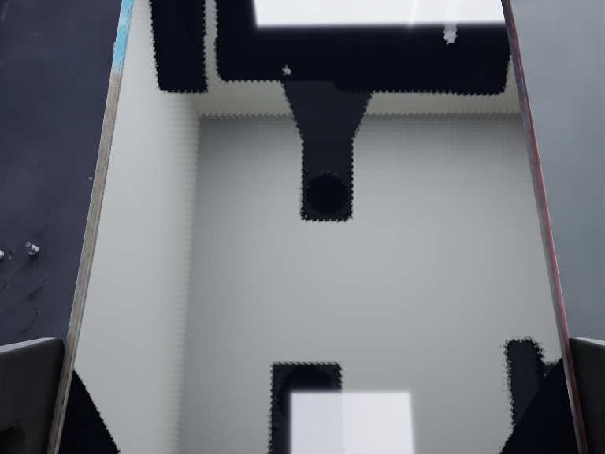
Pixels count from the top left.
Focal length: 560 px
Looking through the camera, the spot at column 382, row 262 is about 90 millimeters away.
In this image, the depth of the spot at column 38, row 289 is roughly 209 millimeters.
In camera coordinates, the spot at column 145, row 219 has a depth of 92 millimeters.
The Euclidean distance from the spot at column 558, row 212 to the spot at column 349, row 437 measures 143 millimeters.
